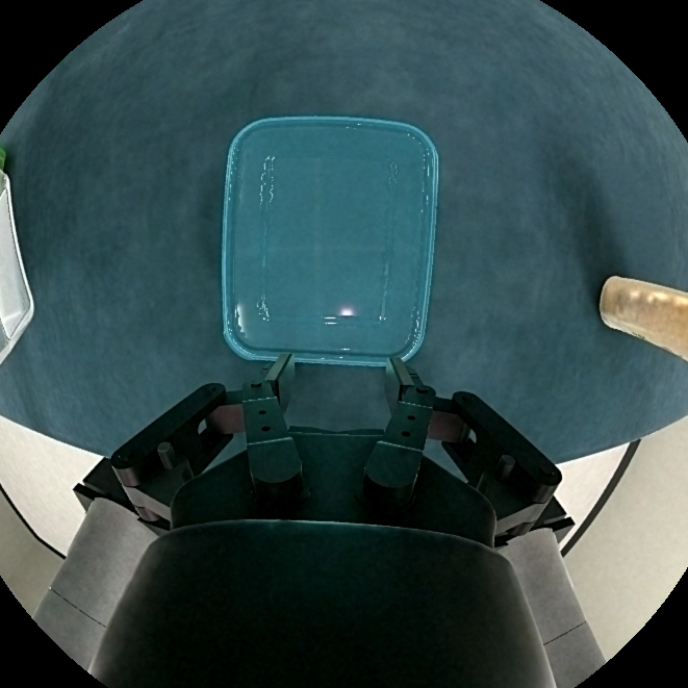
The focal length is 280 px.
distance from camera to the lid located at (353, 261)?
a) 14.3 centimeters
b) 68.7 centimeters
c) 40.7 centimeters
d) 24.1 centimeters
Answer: a
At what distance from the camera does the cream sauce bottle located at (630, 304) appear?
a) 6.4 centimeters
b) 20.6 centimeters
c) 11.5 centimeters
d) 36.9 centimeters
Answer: c
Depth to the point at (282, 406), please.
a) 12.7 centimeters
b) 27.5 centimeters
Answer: a
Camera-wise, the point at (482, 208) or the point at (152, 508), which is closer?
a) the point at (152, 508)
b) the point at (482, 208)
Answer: a
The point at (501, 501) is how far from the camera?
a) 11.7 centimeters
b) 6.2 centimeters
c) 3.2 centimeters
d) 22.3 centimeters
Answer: b
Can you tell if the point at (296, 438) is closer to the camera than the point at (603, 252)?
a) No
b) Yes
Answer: b
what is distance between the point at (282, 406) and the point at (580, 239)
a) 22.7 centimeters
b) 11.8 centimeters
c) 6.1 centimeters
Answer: a
